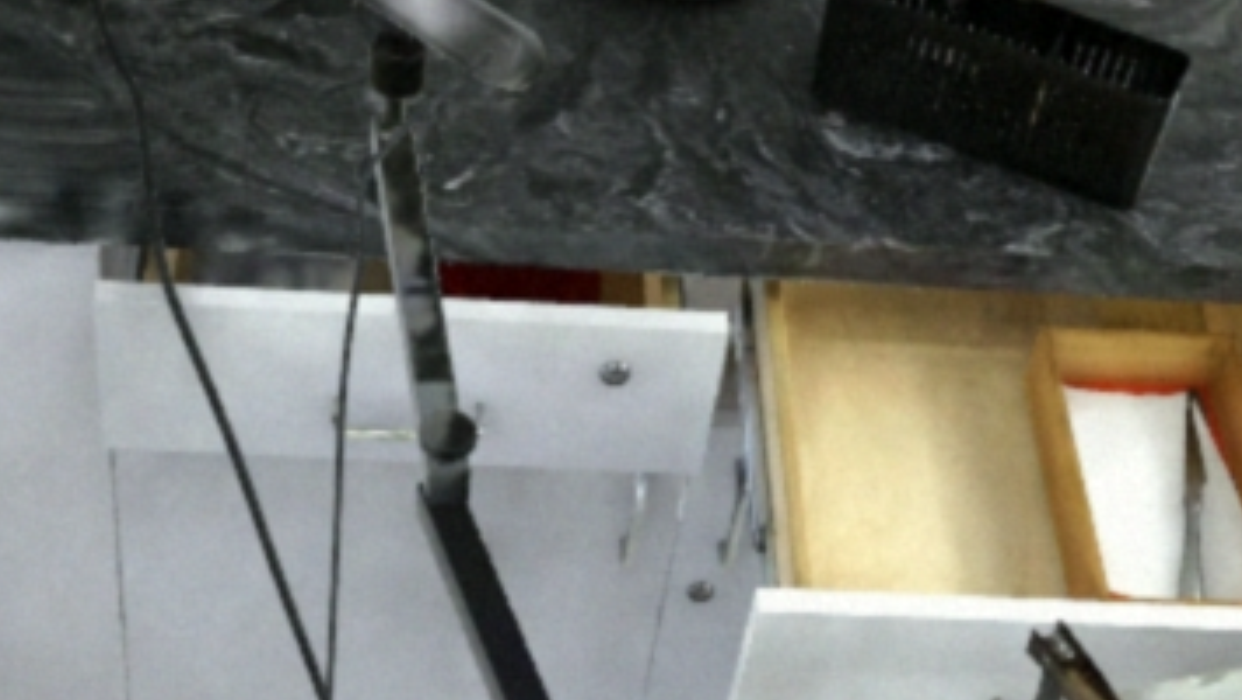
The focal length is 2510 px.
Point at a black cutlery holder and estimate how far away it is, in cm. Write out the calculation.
Location: (1061, 106)
Edge pixels: (822, 11), (1164, 136)
Size in the image = sqrt((1164 - 822)^2 + (136 - 11)^2) = 364 px
Actual size ≈ 25.7 cm
Depth = focal length * actual size / size in the image = 2510 * 25.7 / 364 = 177.2 cm
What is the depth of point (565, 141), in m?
1.798
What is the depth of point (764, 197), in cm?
178.1
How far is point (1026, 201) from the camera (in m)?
1.807
